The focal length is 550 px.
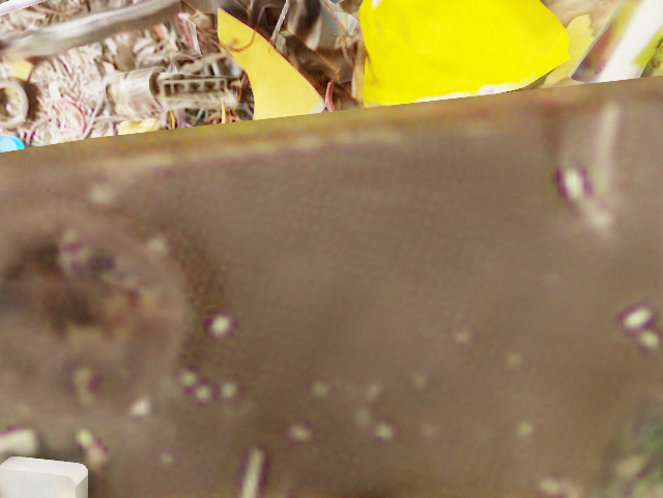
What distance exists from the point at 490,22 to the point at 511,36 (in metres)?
0.020

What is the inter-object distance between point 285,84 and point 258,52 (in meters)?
0.043

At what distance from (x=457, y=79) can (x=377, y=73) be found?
69 millimetres

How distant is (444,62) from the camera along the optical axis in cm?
45.7

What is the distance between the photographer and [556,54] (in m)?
0.432

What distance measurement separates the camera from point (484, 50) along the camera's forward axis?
1.454 ft

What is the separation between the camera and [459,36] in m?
0.443

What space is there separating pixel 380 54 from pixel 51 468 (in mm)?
434

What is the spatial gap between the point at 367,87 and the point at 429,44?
69 mm

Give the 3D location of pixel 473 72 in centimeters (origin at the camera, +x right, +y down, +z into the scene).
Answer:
(11.8, -14.6, 45.5)

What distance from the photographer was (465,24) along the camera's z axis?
1.434 ft

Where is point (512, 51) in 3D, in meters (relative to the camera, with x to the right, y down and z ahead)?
(0.144, -0.157, 0.437)

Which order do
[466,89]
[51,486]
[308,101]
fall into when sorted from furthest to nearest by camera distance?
[308,101]
[466,89]
[51,486]

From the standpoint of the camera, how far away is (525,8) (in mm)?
419

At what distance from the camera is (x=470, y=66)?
45.3 cm

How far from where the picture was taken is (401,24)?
0.452m

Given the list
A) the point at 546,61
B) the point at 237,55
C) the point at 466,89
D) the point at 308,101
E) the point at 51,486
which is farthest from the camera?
the point at 237,55

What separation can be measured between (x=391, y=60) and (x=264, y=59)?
0.431 ft

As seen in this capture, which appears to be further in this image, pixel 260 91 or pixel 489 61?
pixel 260 91

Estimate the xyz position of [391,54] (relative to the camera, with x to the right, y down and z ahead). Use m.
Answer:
(0.051, -0.166, 0.468)

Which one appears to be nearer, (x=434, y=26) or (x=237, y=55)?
(x=434, y=26)

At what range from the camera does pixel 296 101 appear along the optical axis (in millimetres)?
523
